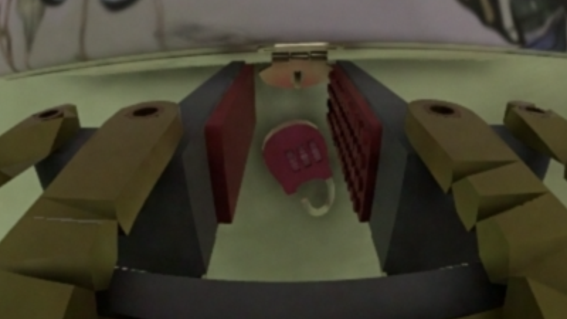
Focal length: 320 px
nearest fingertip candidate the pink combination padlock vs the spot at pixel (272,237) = pink combination padlock
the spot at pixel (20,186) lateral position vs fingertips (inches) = left 7
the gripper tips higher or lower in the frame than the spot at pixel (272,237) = higher
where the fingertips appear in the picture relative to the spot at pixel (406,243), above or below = above
